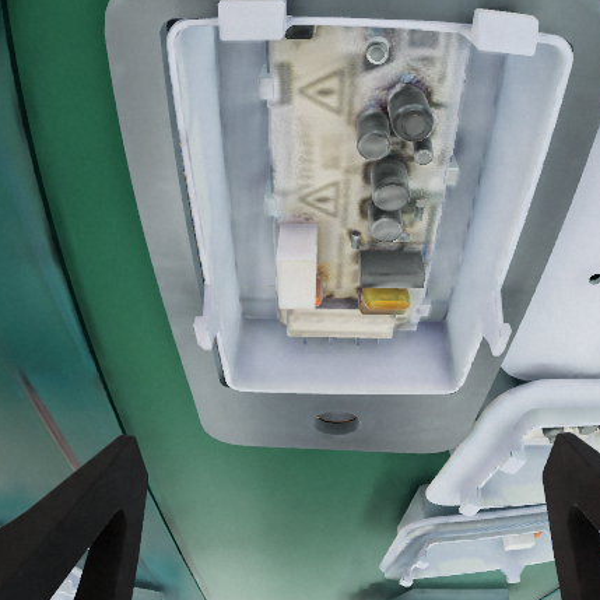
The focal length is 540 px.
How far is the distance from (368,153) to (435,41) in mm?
30

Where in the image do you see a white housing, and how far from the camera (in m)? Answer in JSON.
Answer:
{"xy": [350, 269], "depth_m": 0.160}

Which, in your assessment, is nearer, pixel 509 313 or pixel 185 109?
pixel 185 109

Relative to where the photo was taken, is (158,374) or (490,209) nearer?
(490,209)

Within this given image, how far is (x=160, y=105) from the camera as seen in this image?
9.7 cm

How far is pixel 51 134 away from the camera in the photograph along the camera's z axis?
144mm

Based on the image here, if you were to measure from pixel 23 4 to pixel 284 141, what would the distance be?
81 millimetres

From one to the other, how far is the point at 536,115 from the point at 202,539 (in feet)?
1.225

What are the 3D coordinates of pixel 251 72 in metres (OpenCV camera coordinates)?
(-0.013, -0.056, 0.126)

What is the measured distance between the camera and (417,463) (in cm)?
27.5

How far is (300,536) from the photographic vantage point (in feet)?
1.188

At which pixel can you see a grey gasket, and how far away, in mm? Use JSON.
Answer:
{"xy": [393, 418], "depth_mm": 183}

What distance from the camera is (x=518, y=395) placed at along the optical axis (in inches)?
6.80

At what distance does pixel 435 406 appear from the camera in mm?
175

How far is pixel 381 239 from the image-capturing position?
140 millimetres

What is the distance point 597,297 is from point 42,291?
0.190 metres

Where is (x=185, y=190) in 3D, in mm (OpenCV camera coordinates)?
(-26, -24, 117)

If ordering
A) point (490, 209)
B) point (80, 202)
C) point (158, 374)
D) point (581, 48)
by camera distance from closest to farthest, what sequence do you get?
point (581, 48)
point (490, 209)
point (80, 202)
point (158, 374)

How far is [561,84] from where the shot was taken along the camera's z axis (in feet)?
0.291
